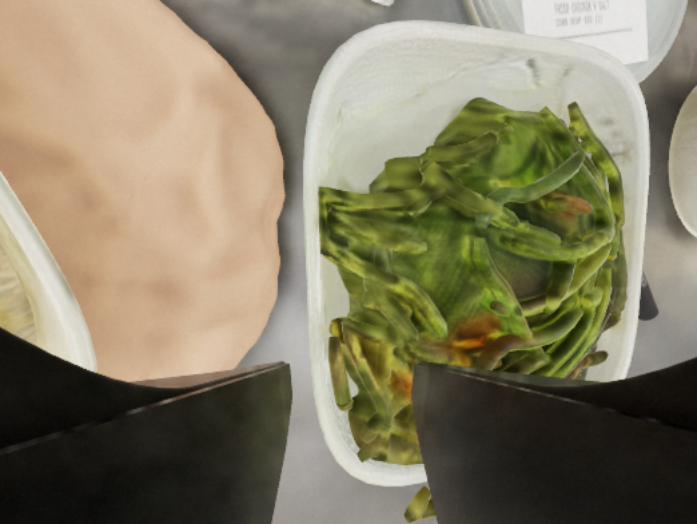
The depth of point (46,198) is 0.13 meters.
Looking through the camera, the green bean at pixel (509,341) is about 0.14 meters away.
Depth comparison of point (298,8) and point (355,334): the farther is point (298,8).
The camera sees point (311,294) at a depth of 0.12 meters.
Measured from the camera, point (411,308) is 0.14 meters away.
